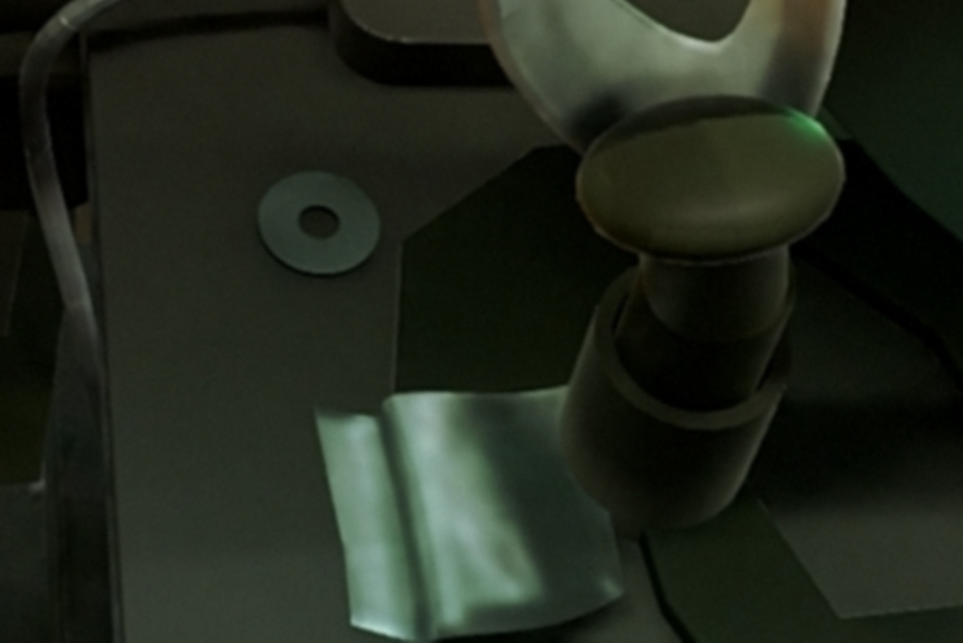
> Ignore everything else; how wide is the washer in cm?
2.1
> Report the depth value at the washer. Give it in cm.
52.1
